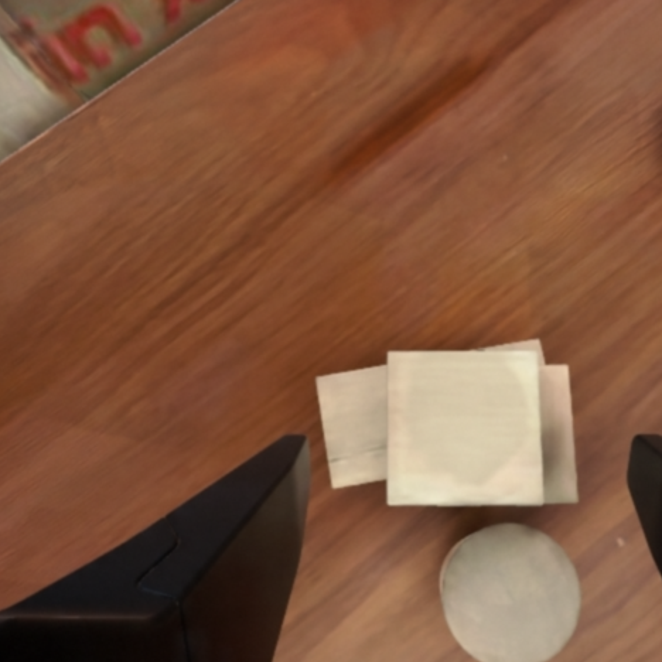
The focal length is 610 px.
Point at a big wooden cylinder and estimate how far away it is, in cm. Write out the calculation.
Location: (511, 613)
Edges: (444, 610), (579, 582)
Size in pixels = sqrt((579 - 444)^2 + (610 - 582)^2) = 138 px
Real size ≈ 3.1 cm
Distance = focal length * real size / size in pixels = 610 * 3.1 / 138 = 13.7 cm
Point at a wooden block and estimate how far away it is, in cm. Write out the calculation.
Location: (444, 453)
Edges: (386, 427), (541, 427)
Size in pixels = 541 - 386 = 155 px
Real size ≈ 2.9 cm
Distance = focal length * real size / size in pixels = 610 * 2.9 / 155 = 11.4 cm
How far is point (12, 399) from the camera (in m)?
0.204
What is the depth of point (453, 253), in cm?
21.1
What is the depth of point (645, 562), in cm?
19.4
